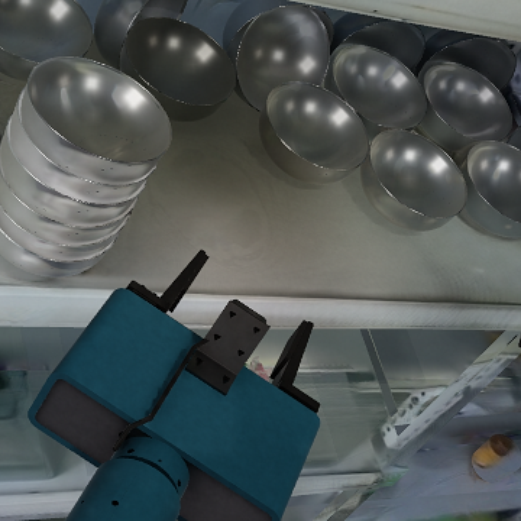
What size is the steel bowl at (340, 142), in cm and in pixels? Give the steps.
Actual span: about 11.7 cm
Edge pixels: (270, 92), (350, 173)
Apparent span = sqrt((350 - 270)^2 + (173 - 92)^2) = 114 px
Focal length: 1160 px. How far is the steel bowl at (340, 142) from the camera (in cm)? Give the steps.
Depth = focal length * actual span / apparent span = 1160 * 11.7 / 114 = 119.1 cm
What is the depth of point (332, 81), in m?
1.221
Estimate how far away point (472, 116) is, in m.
1.346
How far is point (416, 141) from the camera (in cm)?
122.8
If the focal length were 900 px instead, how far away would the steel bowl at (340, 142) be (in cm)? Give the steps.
Depth = focal length * actual span / apparent span = 900 * 11.7 / 114 = 92.4 cm
